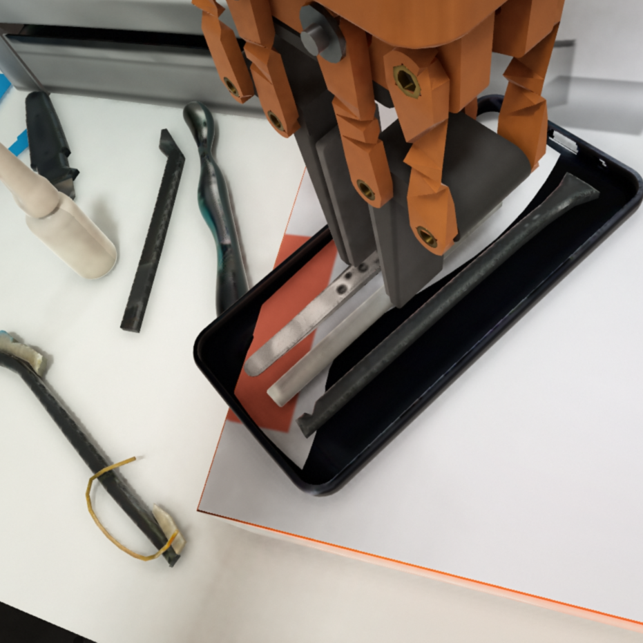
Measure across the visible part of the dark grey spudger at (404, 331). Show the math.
Real size ≈ 14.1 cm
Opposite edges: (296, 421), (585, 182)
Apparent size = √((585 - 296)² + (421 - 182)²) = 375 px
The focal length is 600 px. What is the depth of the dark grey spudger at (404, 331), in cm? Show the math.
Distance from the camera = focal length × real size / apparent size = 600 × 14.1 / 375 = 22.6 cm
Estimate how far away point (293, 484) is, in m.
0.204
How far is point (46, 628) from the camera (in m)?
0.635
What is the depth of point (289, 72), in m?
0.150
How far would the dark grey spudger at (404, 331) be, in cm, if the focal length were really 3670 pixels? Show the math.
Distance from the camera = focal length × real size / apparent size = 3670 × 14.1 / 375 = 138.0 cm
